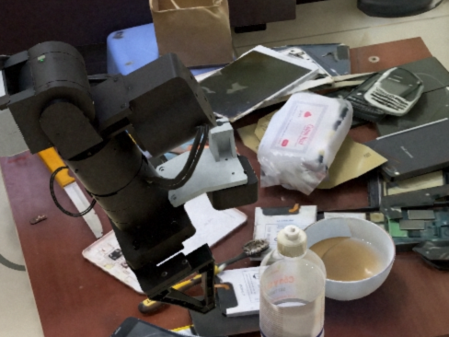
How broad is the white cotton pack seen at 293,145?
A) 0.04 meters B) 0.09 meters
B
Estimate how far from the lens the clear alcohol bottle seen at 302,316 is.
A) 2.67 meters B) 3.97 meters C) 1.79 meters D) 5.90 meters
C
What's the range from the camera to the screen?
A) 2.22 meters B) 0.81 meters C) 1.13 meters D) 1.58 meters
A
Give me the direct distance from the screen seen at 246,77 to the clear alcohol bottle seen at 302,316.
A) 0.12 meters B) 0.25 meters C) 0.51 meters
C
